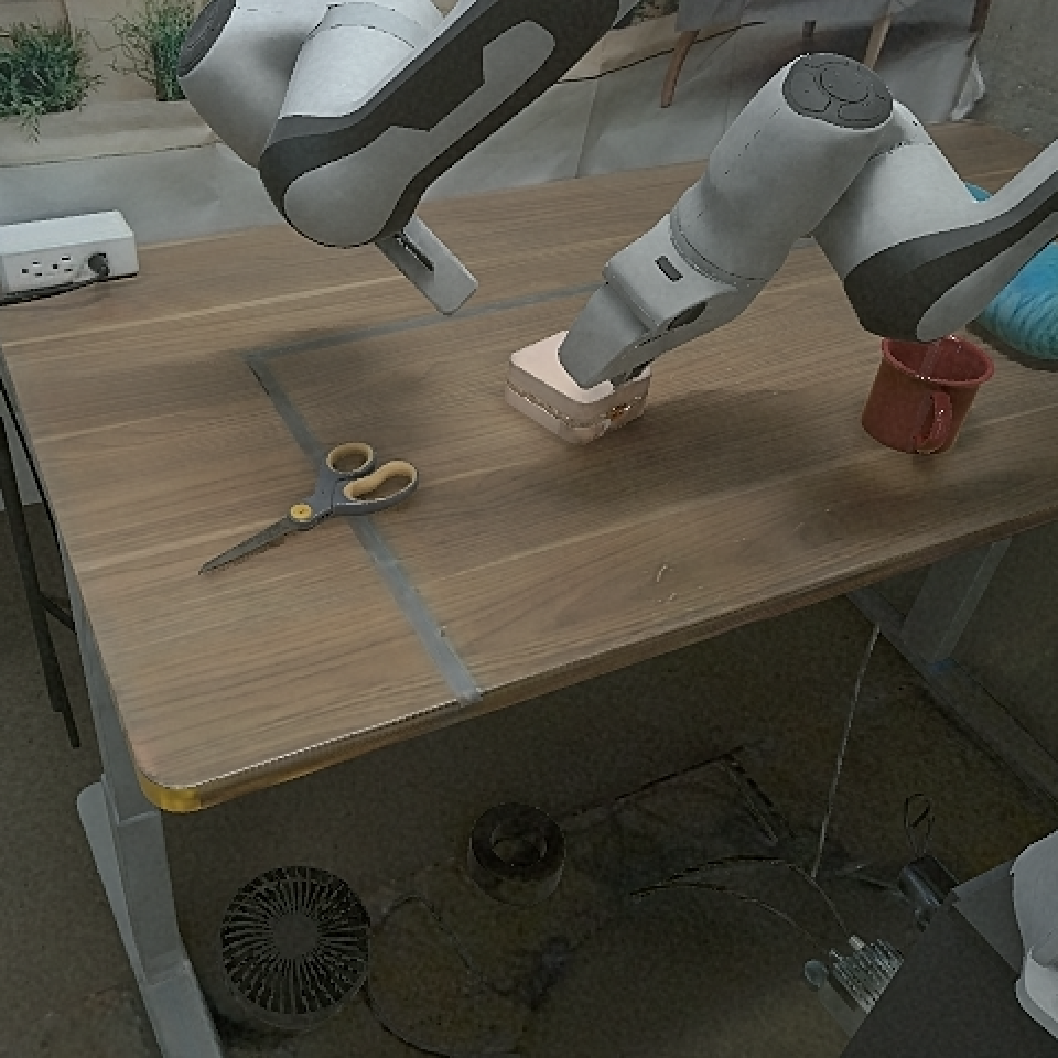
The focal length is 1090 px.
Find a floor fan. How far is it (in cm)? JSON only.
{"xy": [311, 970], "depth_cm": 140.9}
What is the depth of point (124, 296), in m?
1.133
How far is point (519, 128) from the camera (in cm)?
133.7
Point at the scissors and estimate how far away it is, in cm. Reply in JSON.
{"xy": [331, 492], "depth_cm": 86.9}
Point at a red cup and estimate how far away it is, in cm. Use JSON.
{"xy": [924, 386], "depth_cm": 92.9}
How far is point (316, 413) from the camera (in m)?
0.983
